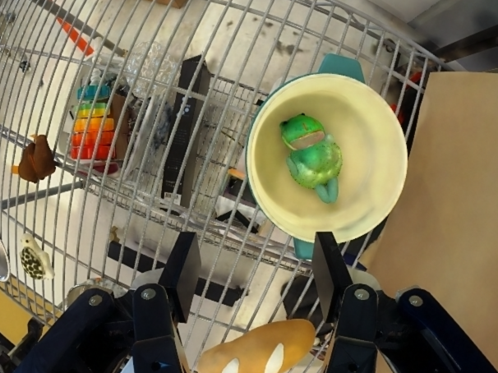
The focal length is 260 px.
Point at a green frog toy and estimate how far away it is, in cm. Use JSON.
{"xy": [315, 158], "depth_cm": 20.5}
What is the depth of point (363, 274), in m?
0.091
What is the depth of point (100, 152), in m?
0.597
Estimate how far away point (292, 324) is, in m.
0.243
